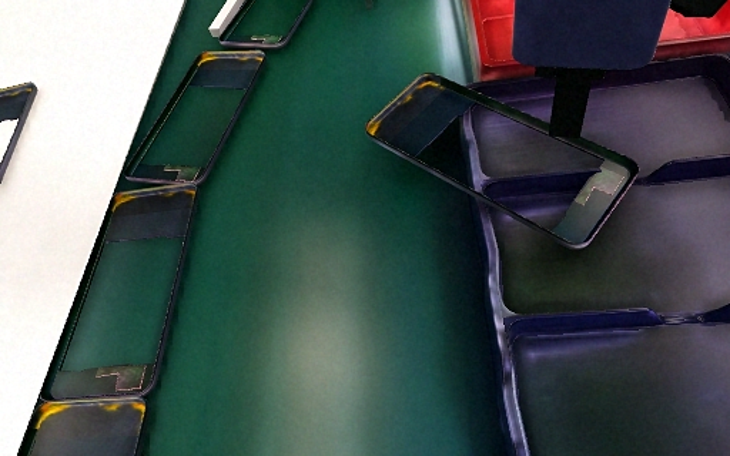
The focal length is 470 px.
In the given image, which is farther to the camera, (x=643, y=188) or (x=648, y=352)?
(x=643, y=188)

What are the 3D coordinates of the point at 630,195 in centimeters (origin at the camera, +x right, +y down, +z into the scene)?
(16.9, -2.0, 29.9)

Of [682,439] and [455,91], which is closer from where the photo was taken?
[682,439]

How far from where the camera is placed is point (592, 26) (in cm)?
15.1

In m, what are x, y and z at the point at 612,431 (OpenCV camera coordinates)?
(0.121, 0.099, 0.229)

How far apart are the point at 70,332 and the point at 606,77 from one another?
424 mm

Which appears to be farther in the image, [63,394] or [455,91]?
[455,91]

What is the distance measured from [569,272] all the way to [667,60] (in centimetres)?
18.3

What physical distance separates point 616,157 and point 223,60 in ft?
1.222

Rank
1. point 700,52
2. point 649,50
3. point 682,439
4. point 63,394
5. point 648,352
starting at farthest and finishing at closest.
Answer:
point 700,52
point 63,394
point 648,352
point 682,439
point 649,50

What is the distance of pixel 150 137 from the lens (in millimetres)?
424

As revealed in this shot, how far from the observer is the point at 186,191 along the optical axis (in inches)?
15.02

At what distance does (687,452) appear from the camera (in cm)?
21.9

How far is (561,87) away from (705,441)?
0.180m

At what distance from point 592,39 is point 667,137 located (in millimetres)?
211

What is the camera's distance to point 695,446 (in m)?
0.220

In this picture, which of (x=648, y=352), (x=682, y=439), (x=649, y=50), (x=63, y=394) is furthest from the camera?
(x=63, y=394)

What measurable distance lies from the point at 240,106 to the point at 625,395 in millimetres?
362

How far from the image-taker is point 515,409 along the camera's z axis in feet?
0.742

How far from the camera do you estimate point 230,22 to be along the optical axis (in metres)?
0.501

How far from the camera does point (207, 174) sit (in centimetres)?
38.5

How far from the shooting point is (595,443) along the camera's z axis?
0.747 feet

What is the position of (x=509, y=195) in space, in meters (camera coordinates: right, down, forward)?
(0.097, -0.021, 0.314)
